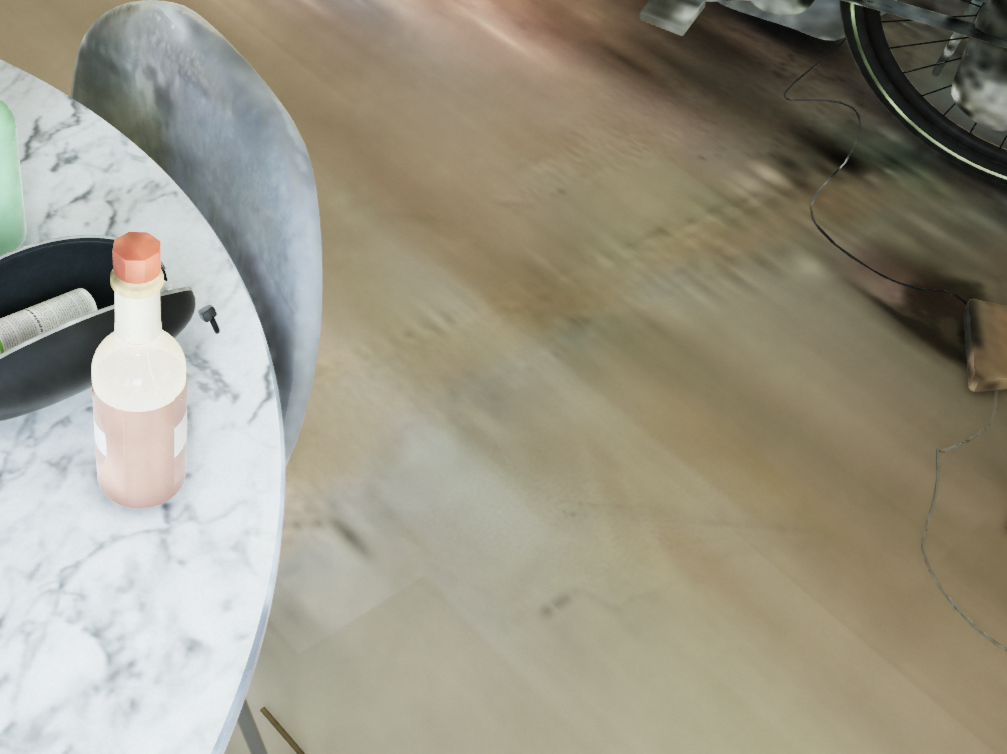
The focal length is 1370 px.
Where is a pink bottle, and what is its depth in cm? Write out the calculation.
Pixel: (148, 460)
Edges: (92, 389), (186, 389)
Span in the image = 186 - 92 = 94 px
Real span ≈ 4.9 cm
Depth = focal length * real span / span in the image = 1370 * 4.9 / 94 = 71.4 cm
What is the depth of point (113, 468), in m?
0.754
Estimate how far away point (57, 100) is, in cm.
107.0
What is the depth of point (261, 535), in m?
0.773
